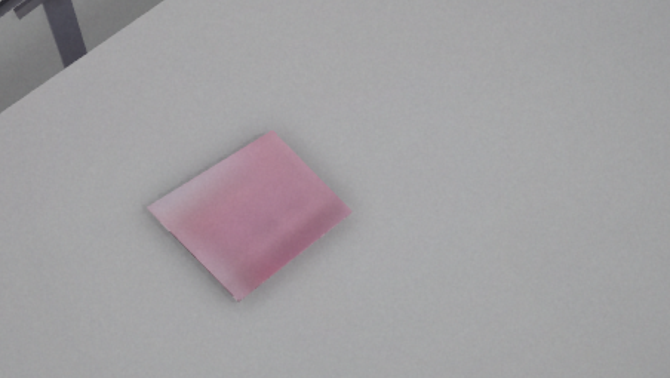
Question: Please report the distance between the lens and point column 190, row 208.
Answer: From the viewpoint of this photo, point column 190, row 208 is 28.2 inches away.

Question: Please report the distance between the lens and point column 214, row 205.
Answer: From the viewpoint of this photo, point column 214, row 205 is 28.2 inches away.

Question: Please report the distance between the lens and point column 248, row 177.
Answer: From the viewpoint of this photo, point column 248, row 177 is 28.3 inches away.

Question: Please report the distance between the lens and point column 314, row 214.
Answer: From the viewpoint of this photo, point column 314, row 214 is 28.2 inches away.

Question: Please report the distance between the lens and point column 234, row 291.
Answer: From the viewpoint of this photo, point column 234, row 291 is 28.0 inches away.

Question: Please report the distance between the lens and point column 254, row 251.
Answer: From the viewpoint of this photo, point column 254, row 251 is 28.1 inches away.

